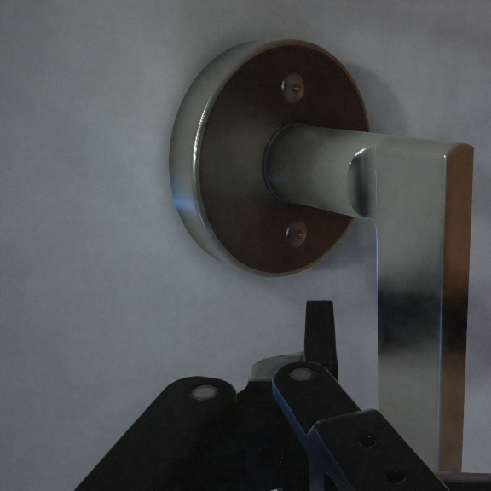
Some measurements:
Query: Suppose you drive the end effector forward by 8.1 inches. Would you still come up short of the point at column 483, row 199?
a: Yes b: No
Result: b: No
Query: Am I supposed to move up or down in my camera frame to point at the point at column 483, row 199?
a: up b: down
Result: a: up
